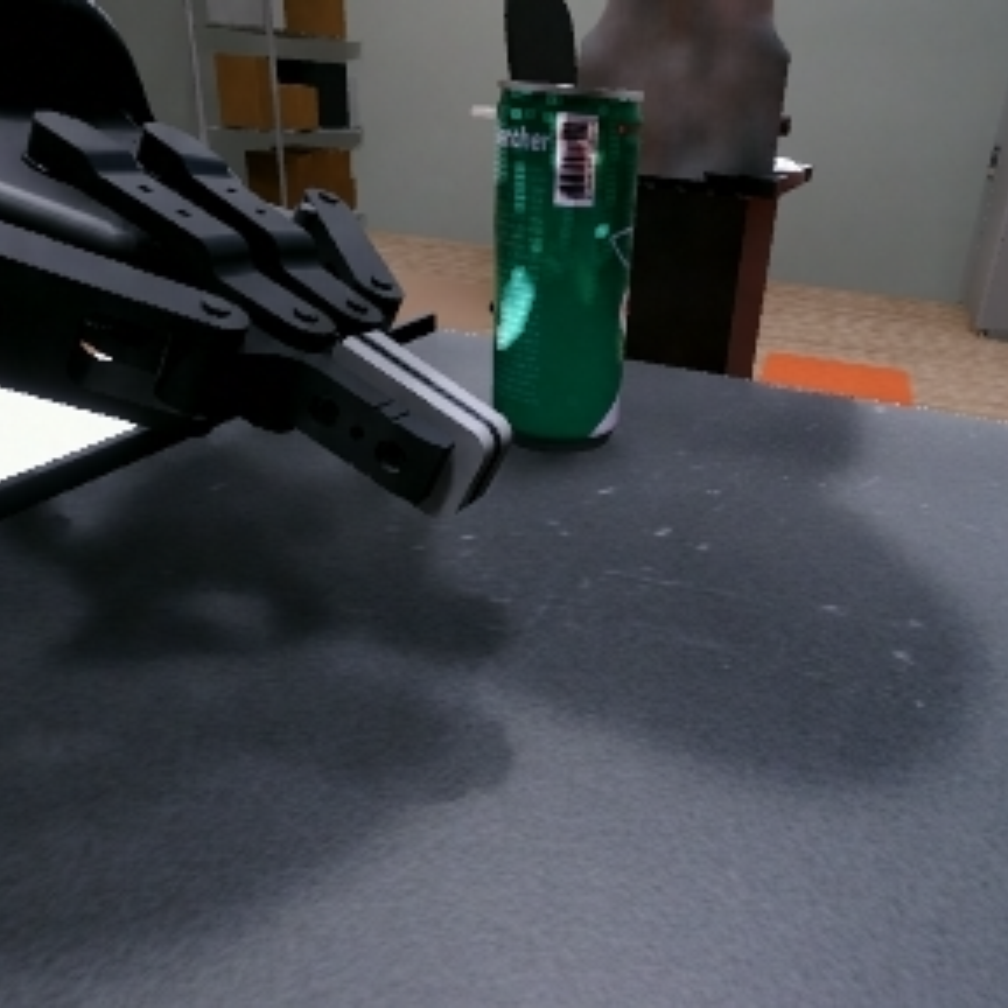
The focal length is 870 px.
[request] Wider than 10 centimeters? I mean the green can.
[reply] No
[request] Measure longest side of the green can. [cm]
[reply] Maybe 12.9 centimeters.
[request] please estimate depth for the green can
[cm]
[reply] 32.0 centimeters.
